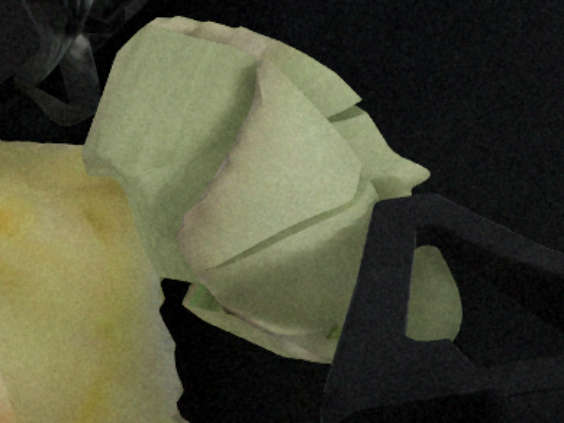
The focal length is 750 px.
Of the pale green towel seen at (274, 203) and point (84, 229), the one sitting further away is point (84, 229).
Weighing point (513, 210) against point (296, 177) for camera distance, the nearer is point (296, 177).
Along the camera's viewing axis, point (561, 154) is 32 cm out.
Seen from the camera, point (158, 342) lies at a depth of 38 cm.
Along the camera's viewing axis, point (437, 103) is 35 cm out.
